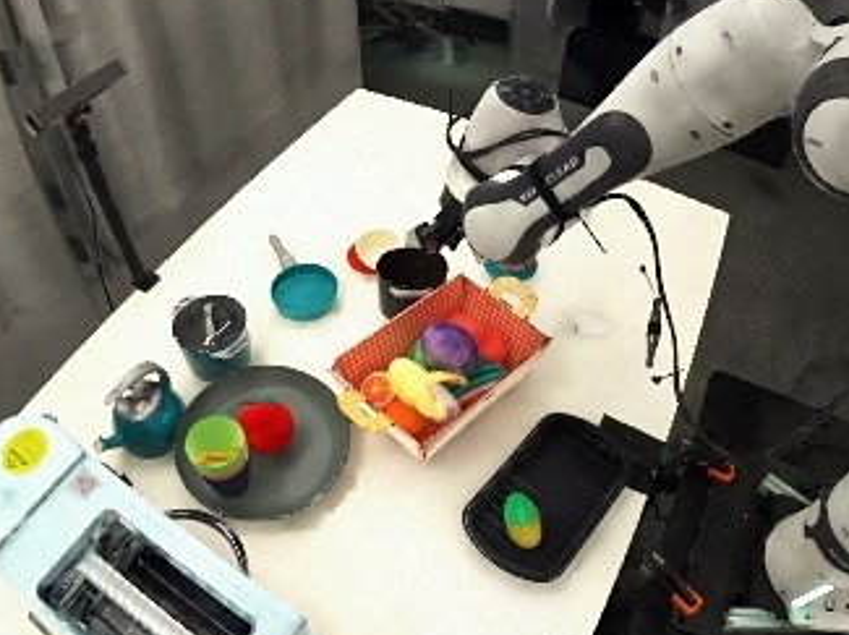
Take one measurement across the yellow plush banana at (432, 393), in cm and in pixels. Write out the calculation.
Physical size: about 9.6 cm
Edge pixels: (389, 380), (456, 401)
Apparent size = sqrt((456 - 389)^2 + (401 - 380)^2) = 70 px
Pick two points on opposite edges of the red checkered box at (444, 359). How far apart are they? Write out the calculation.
Physical size: about 18.5 cm
Edge pixels: (403, 311), (485, 407)
Apparent size = sqrt((485 - 403)^2 + (407 - 311)^2) = 126 px
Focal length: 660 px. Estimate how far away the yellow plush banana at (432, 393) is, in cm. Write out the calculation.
Depth = focal length * physical size / apparent size = 660 * 9.6 / 70 = 90.5 cm
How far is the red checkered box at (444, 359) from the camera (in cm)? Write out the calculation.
Depth = focal length * physical size / apparent size = 660 * 18.5 / 126 = 96.9 cm
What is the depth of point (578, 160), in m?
0.557
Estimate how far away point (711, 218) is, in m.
1.248
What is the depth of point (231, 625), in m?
0.727
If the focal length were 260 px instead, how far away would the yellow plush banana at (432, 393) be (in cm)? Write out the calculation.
Depth = focal length * physical size / apparent size = 260 * 9.6 / 70 = 35.7 cm
